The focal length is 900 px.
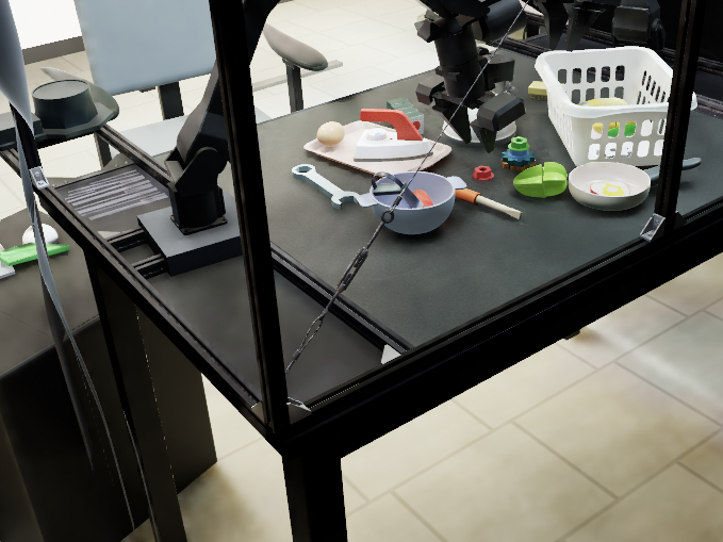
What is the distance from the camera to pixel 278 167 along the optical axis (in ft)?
4.893

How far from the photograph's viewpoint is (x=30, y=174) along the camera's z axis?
4.703 ft

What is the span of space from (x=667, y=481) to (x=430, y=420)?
1.718ft

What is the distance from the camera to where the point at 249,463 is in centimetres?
198.9

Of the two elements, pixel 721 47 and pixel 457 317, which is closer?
pixel 457 317

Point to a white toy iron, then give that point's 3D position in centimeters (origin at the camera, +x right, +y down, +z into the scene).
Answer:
(400, 146), at (6.4, -20.3, 147.0)

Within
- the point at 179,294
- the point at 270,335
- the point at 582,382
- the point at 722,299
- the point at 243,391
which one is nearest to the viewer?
the point at 270,335

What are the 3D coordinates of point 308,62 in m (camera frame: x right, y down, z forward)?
(-0.135, -0.531, 2.298)

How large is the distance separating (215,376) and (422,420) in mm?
1132

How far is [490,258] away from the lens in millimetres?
1210

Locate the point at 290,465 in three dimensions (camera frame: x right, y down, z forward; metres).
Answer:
(-0.079, 0.217, 1.007)

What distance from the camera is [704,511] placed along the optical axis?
1.804 meters

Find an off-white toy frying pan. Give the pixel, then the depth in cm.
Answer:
(592, 170), 137.8 cm

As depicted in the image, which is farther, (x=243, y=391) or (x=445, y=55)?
(x=445, y=55)

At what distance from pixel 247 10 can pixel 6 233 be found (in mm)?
993

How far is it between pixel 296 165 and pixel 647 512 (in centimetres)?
99.6

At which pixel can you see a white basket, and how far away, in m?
(576, 143), 1.394 m

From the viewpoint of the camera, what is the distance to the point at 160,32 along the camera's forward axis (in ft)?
7.986

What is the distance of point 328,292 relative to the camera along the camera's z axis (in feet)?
3.726

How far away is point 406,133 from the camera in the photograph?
4.844 feet
